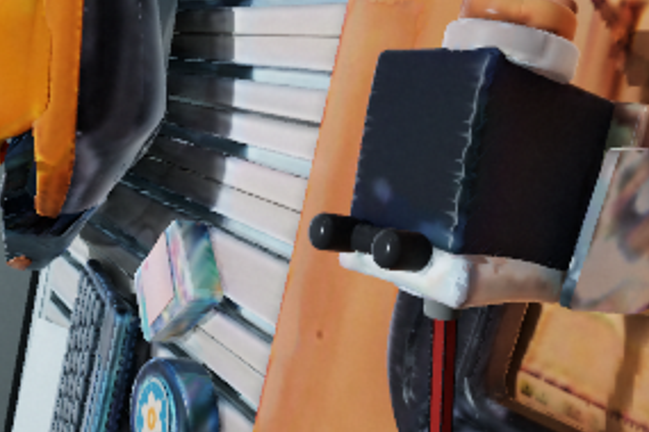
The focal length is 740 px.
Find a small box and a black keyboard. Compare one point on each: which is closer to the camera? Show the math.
Small box: pixel (174, 308), depth ≈ 43.6 cm
Black keyboard: pixel (101, 342), depth ≈ 51.6 cm
Compare the depths: 43.6 < 51.6
Closer: small box
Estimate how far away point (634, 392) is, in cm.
22.4
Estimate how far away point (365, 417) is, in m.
0.320
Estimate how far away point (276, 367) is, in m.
0.378
